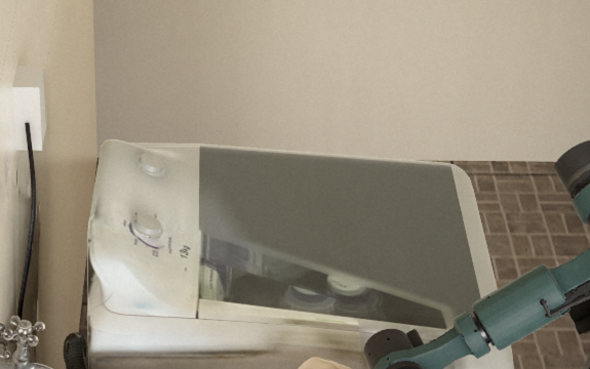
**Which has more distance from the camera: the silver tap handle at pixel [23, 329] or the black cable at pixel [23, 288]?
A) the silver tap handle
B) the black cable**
B

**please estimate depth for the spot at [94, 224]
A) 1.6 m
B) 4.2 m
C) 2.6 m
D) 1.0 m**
C

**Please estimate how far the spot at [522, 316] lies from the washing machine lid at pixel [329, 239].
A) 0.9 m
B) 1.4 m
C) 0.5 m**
A

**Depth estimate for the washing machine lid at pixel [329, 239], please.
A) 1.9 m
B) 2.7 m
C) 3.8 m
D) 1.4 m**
B

